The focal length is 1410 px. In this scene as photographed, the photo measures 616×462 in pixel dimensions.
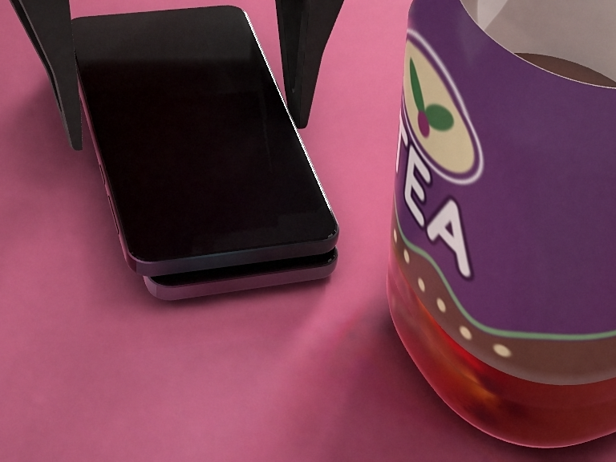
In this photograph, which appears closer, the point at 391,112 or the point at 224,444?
the point at 224,444

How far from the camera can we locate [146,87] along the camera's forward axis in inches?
22.76

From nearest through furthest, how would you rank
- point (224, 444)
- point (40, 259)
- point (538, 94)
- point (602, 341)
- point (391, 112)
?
point (538, 94)
point (602, 341)
point (224, 444)
point (40, 259)
point (391, 112)

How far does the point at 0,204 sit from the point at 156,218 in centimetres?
6.7

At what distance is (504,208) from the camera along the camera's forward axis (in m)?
0.411

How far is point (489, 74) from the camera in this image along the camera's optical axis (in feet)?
1.309

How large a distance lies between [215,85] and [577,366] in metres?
0.212

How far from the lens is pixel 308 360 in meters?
0.502

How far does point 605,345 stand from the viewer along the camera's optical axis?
441 mm

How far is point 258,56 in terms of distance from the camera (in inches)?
23.66

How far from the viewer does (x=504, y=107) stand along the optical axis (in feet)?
1.300

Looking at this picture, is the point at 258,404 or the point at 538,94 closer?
the point at 538,94

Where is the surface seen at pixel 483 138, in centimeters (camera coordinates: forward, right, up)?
(40.3, 5.0, 2.6)

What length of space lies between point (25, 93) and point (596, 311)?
27.8 cm

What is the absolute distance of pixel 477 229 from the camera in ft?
1.391

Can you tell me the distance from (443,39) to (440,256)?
0.072 m

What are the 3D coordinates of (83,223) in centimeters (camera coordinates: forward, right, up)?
(54.2, -8.6, 0.3)
